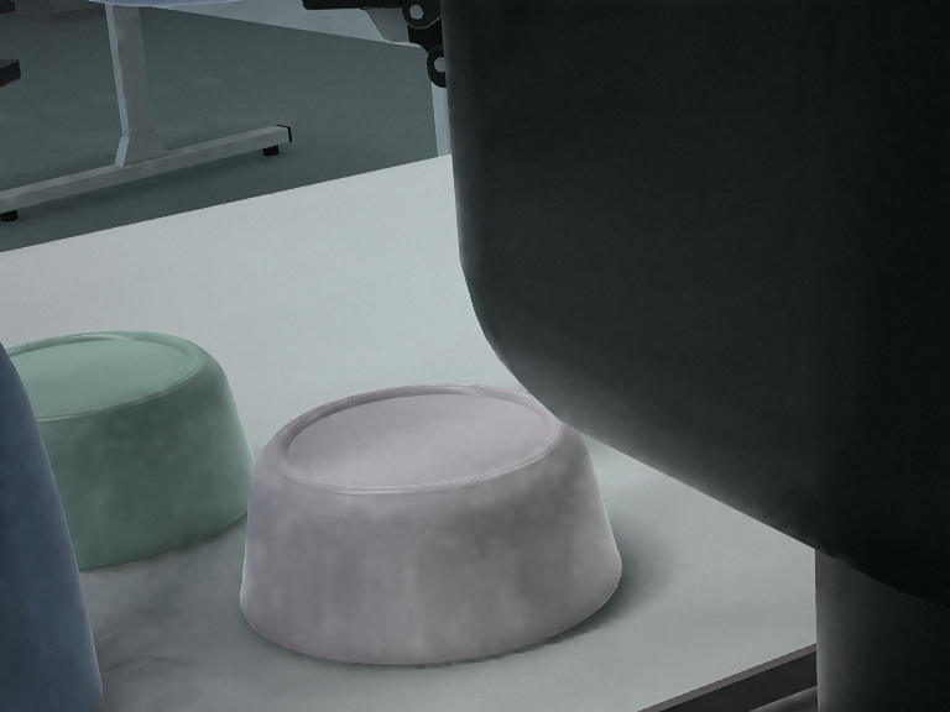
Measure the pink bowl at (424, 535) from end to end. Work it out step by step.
Actual size: about 10.5 cm
Opposite edges: (246, 537), (605, 511)
Apparent size = sqrt((605 - 246)^2 + (537 - 511)^2) = 360 px
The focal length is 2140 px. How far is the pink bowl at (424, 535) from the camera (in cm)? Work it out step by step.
Distance from the camera = focal length * actual size / apparent size = 2140 * 10.5 / 360 = 62.4 cm
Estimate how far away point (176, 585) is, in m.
0.663
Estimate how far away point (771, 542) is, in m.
0.658
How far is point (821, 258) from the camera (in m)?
0.272
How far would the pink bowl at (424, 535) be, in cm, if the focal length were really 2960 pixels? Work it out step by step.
Distance from the camera = focal length * actual size / apparent size = 2960 * 10.5 / 360 = 86.3 cm
